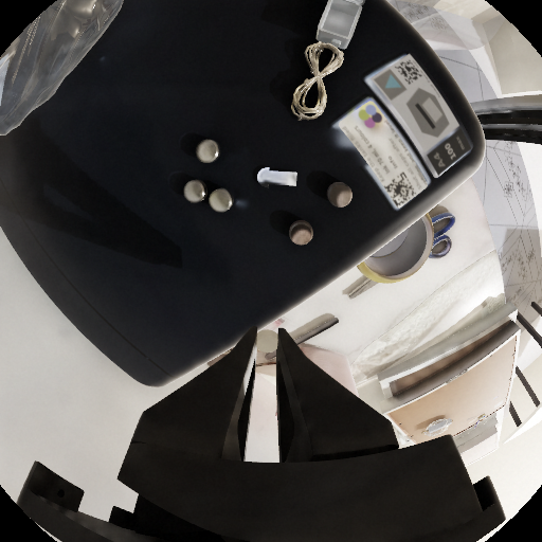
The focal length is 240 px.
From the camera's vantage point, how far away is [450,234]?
0.265 m

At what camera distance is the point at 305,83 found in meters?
0.079

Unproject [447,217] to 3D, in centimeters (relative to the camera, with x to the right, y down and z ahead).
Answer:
(23.1, -7.0, 24.7)

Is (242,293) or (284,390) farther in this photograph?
(242,293)

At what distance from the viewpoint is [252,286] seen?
0.135 meters

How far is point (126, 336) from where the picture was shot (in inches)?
6.70

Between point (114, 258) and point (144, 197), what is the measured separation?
52mm

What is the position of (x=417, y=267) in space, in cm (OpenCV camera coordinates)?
(15.3, -0.4, 21.7)

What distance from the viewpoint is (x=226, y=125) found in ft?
0.316

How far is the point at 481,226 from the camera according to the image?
0.251 metres

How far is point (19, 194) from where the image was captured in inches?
4.64

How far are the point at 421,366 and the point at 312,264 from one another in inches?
14.66

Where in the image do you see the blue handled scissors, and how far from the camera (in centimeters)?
(439, 238), 26.2 centimeters

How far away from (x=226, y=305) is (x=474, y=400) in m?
0.634

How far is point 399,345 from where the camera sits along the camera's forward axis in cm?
35.0

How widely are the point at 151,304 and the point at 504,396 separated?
32.78 inches

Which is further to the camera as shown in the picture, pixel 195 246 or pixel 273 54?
pixel 195 246

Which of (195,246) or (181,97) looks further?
(195,246)
